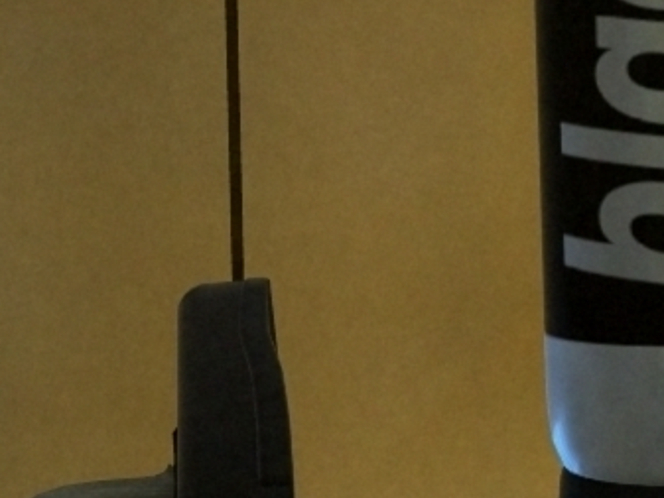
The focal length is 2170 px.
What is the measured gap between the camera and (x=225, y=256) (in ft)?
4.54

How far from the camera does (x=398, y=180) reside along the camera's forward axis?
1.45m

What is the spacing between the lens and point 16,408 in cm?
131.4

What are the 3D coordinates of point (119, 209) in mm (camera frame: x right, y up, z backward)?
(-132, 24, -1342)

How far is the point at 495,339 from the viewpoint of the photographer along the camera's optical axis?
150.1 centimetres

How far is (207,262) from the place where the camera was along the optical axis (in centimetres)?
137.8

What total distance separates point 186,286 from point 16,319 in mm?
117

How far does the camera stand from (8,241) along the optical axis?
130.4 centimetres

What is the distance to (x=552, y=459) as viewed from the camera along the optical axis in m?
1.53

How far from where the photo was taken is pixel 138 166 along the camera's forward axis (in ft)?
4.42

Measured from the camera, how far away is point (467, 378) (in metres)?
1.49

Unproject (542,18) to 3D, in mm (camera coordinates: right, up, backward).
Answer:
(15, 16, -156)

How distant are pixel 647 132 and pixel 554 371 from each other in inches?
0.76

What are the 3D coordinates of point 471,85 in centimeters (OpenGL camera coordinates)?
(9.4, 11.1, -147.7)
